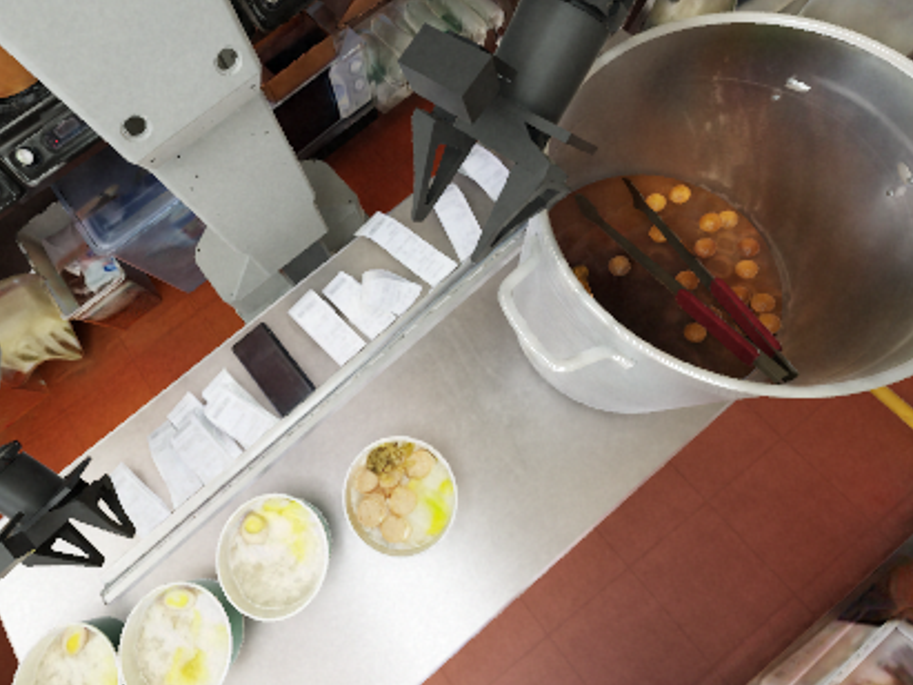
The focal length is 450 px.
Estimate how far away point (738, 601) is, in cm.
123.5
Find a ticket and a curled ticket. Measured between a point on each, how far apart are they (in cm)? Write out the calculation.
Ticket: pixel (247, 421), depth: about 74.8 cm
Curled ticket: pixel (352, 308), depth: about 78.9 cm
Gap in the image plane: about 25.4 cm
Depth gap = 78.9 - 74.8 = 4.1 cm
Distance = sqrt(gap in the image plane^2 + depth gap^2) = sqrt(25.4^2 + 4.1^2) = 25.7 cm
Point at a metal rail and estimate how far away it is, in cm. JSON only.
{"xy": [363, 368], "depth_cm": 73.9}
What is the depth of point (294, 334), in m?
0.79
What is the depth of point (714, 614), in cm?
123.3
